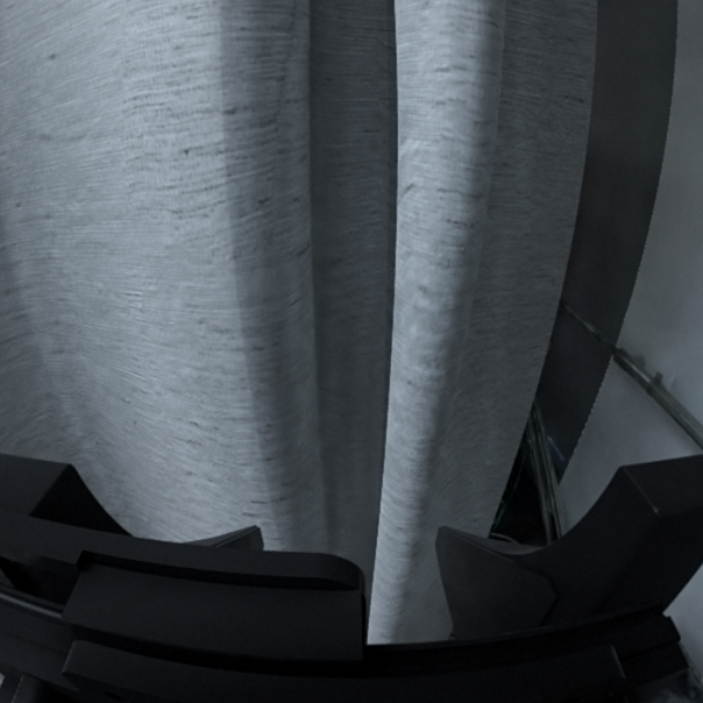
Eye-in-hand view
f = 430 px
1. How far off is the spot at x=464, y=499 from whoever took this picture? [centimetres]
Roughly 46.8 cm.
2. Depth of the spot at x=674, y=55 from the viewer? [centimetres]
Roughly 62.1 cm.
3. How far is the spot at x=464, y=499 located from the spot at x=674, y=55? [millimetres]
Roughly 1048 mm.
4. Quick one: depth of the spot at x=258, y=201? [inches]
Roughly 6.4 in.
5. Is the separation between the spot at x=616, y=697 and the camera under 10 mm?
No.
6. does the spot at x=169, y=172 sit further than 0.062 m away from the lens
Yes.
